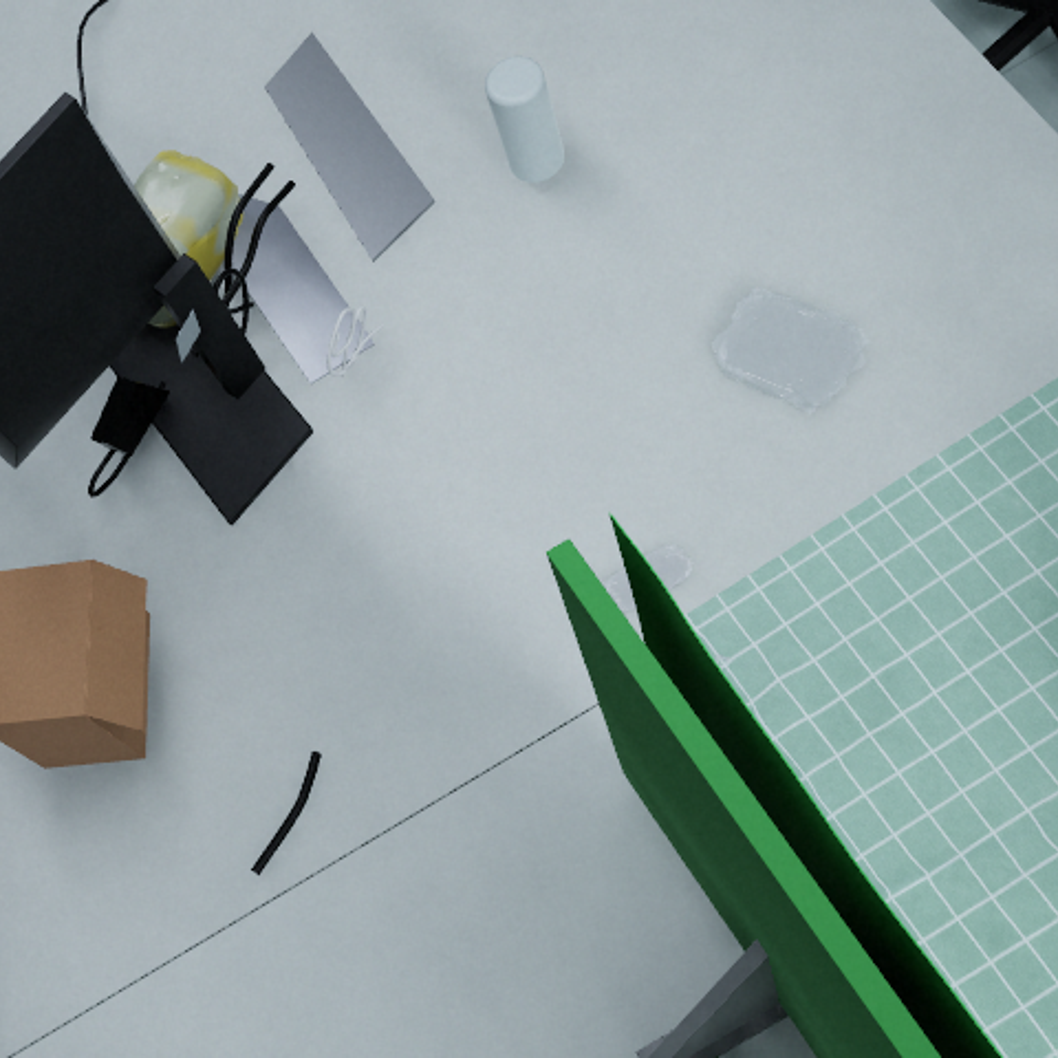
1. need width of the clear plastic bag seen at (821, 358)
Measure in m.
0.14 m
